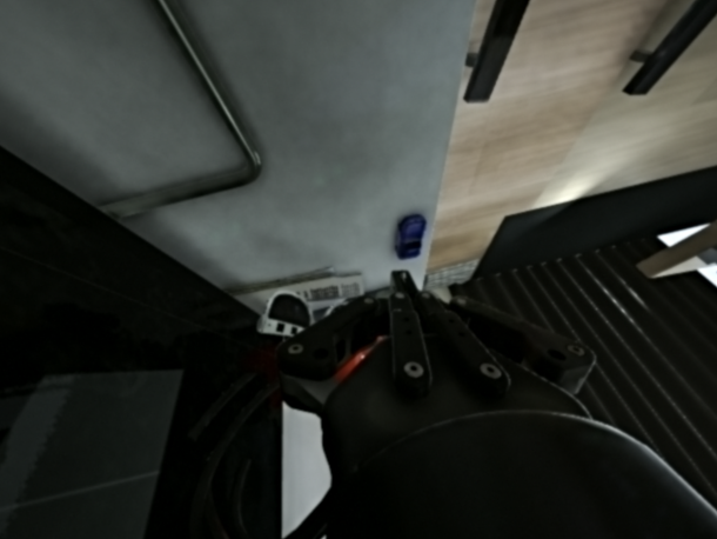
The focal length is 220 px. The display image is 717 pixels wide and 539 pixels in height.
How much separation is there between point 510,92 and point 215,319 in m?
1.018

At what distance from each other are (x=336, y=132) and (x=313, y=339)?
6.03 inches

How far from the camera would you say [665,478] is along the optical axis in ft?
0.102

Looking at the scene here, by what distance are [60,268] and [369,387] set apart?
6.81 inches

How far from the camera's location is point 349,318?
0.348 feet

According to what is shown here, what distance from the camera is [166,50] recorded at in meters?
0.124

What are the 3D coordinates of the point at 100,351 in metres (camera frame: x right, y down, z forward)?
(-0.145, 0.047, 0.131)

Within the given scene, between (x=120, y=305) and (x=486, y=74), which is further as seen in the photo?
(x=486, y=74)

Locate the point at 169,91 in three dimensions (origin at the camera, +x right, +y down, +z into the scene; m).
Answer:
(-0.110, -0.104, 0.138)

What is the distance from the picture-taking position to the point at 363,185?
0.213 metres

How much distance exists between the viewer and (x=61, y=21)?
112mm

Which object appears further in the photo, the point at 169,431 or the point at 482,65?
the point at 482,65

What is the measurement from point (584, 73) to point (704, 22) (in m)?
0.228

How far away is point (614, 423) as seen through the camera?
1.231 metres

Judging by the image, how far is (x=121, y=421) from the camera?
132mm

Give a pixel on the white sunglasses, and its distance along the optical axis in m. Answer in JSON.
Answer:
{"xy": [276, 314], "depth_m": 0.202}

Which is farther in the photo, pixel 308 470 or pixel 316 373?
pixel 308 470

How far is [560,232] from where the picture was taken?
1.467 metres
